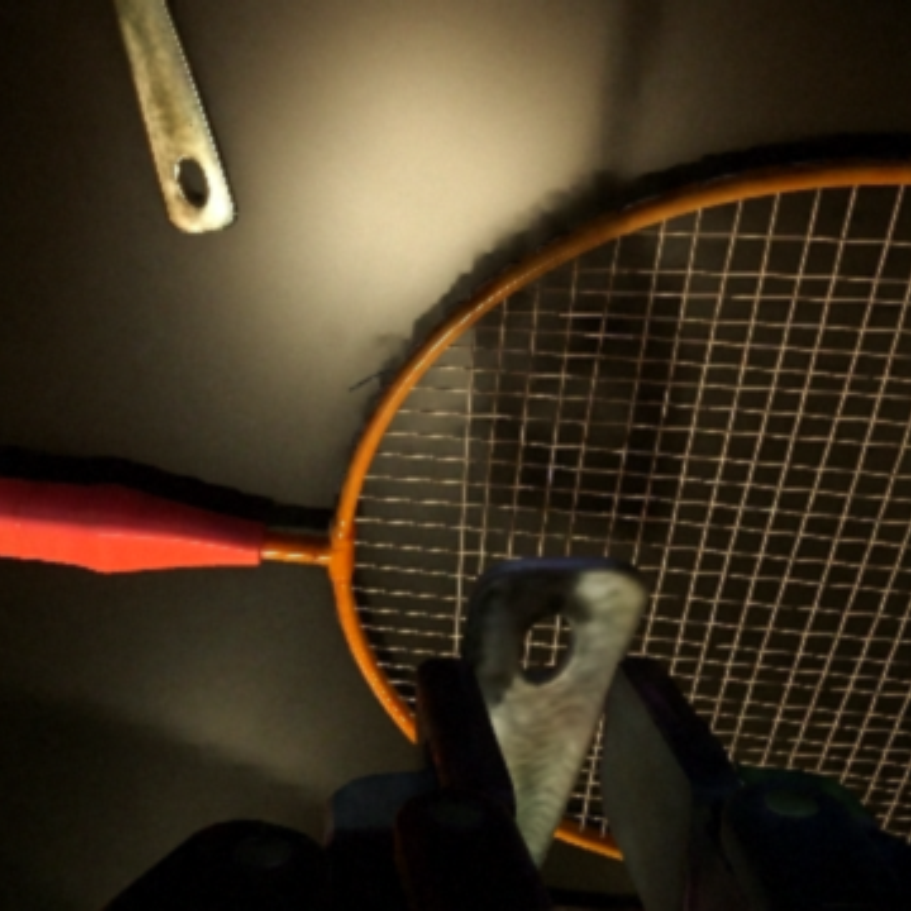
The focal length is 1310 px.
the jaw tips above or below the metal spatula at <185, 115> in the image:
below
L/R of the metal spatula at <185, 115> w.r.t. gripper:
left
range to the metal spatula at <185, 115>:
34.5 centimeters
